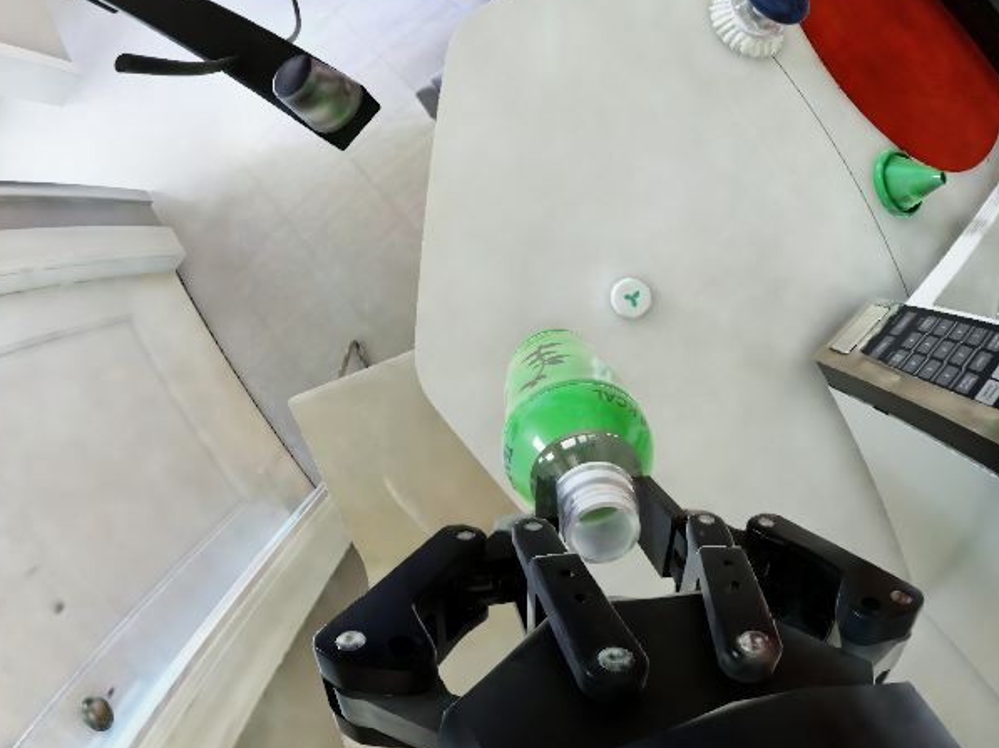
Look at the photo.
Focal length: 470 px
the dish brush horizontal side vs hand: right
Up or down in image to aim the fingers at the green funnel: up
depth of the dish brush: 0.255 m
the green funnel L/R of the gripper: right
